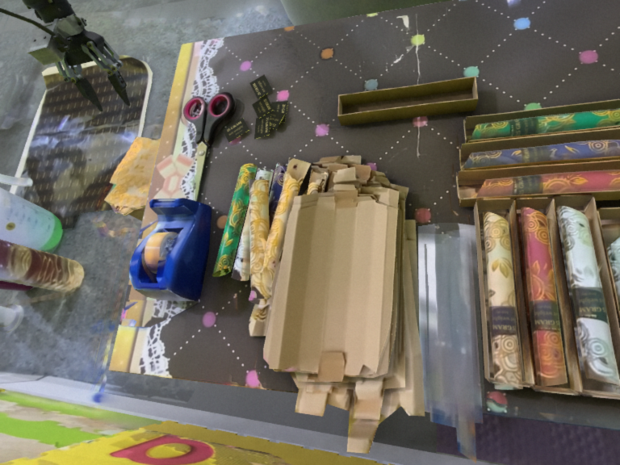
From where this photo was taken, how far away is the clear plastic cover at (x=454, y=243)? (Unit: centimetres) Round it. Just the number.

29

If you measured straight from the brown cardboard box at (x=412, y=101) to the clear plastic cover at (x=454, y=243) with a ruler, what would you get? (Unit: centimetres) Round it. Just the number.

15

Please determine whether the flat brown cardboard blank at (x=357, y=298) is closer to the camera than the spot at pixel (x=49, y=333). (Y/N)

Y

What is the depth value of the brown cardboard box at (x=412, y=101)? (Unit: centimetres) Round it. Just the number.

36

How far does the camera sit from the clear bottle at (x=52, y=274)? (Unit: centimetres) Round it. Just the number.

64

